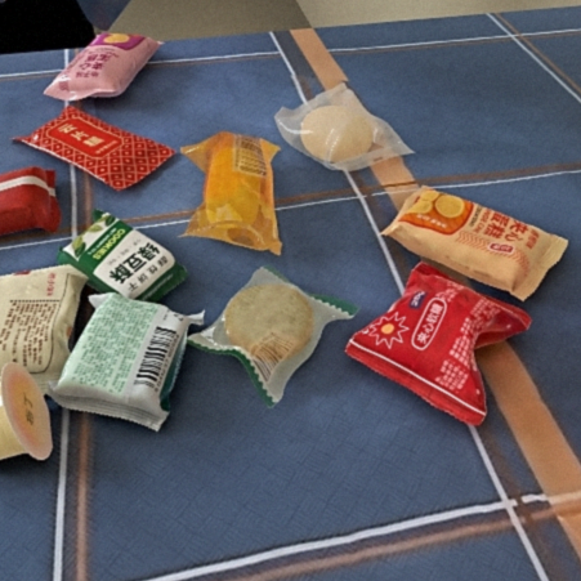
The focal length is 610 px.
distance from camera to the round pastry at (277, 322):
34 centimetres
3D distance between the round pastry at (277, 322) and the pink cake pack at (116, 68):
30 centimetres
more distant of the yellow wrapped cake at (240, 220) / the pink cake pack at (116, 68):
the pink cake pack
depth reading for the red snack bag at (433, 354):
32 centimetres
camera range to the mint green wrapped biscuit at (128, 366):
32 centimetres
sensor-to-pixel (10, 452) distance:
29 centimetres
